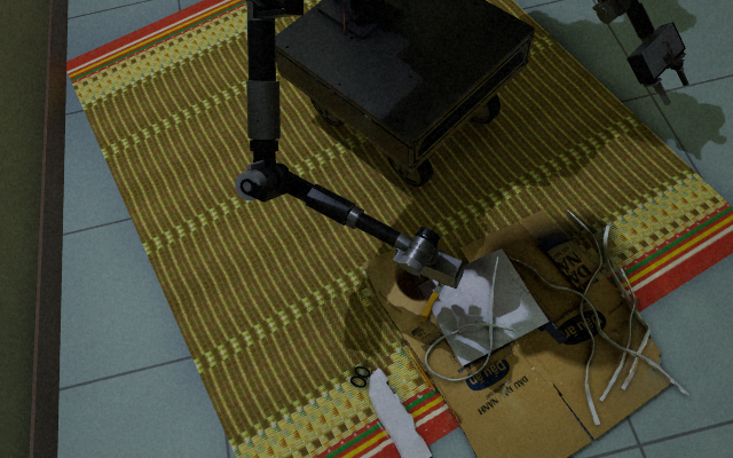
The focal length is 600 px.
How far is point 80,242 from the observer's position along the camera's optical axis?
1867 millimetres

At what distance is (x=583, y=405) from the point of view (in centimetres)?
150.2

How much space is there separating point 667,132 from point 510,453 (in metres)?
1.122

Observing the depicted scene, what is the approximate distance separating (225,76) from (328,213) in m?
1.111

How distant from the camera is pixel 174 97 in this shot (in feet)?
6.944

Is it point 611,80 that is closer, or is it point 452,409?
point 452,409

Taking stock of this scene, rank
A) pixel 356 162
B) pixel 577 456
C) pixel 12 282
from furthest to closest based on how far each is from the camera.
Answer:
pixel 356 162 → pixel 12 282 → pixel 577 456

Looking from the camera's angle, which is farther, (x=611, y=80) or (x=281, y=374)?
(x=611, y=80)

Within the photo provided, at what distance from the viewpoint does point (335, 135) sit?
1979 millimetres

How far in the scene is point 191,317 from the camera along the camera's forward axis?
1713 millimetres

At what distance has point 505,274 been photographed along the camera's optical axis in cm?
168.7

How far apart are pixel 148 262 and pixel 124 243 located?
11.3 cm

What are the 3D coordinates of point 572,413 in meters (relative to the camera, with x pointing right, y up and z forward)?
(0.515, -0.463, 1.495)

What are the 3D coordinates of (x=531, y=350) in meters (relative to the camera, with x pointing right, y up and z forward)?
(0.437, -0.322, 1.578)

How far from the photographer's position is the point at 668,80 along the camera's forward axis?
197.4cm

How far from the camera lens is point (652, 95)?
1.951m

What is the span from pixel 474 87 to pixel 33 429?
4.638 feet
